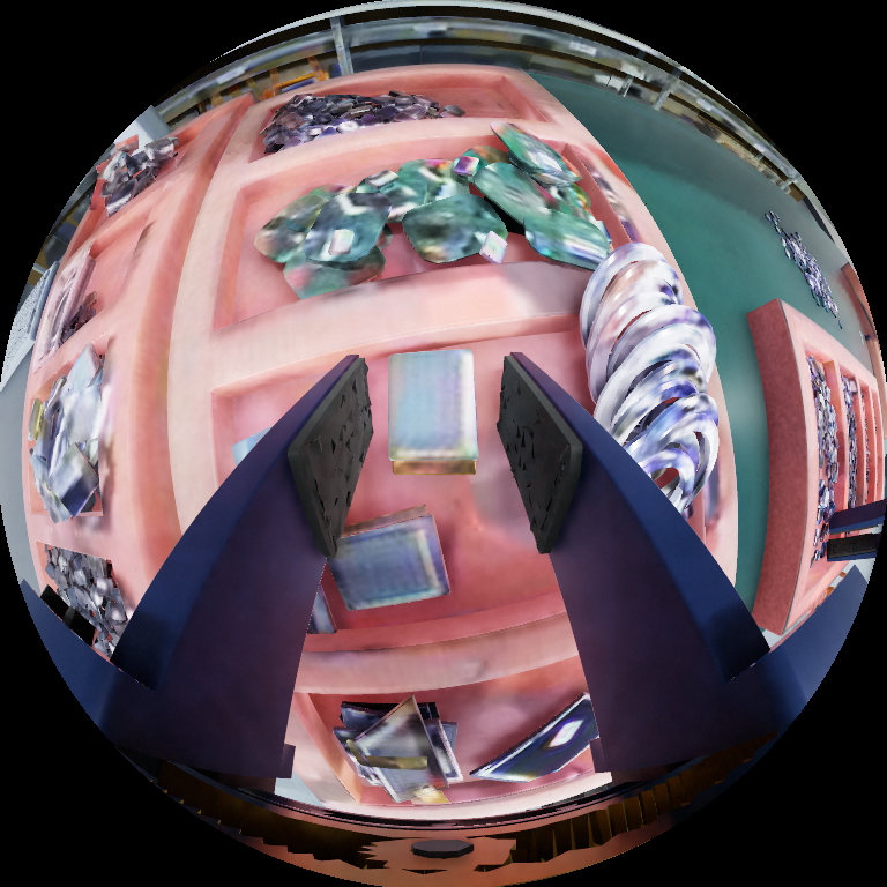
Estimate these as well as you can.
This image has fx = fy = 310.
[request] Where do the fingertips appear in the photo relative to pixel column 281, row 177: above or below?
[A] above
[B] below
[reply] [B]
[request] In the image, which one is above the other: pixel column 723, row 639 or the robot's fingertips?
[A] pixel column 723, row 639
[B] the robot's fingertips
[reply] [B]
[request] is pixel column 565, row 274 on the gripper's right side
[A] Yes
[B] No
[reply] [A]
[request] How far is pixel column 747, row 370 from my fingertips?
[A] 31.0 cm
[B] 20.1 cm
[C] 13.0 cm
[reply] [B]
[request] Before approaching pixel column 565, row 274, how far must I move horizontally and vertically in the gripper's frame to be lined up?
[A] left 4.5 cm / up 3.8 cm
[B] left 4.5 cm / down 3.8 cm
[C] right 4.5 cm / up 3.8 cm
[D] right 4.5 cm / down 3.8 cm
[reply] [C]
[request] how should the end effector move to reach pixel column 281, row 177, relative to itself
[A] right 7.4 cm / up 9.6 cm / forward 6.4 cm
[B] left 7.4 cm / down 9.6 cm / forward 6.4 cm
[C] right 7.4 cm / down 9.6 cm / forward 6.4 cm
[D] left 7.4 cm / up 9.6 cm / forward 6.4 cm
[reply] [D]
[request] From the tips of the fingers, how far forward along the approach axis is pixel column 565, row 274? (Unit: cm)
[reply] 1.9 cm
